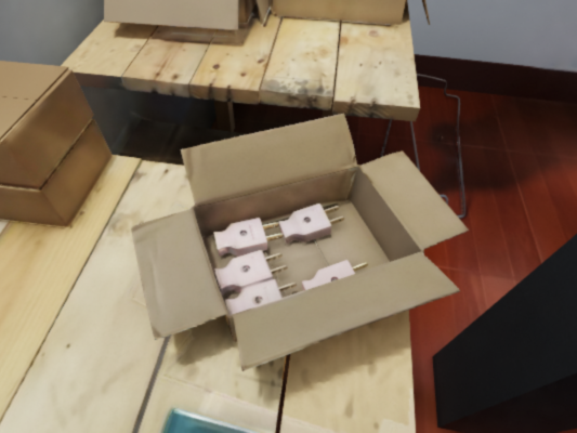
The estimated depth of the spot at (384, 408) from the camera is 259 mm.
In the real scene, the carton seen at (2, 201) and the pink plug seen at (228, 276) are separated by 218 mm, point to point.
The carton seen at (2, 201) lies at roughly 317 mm from the camera.
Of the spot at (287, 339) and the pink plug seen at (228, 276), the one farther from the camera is the pink plug seen at (228, 276).
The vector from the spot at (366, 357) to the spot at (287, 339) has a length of 89 mm.
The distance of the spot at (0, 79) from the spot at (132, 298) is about 217 mm.
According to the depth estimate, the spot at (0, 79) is 301 mm from the camera.
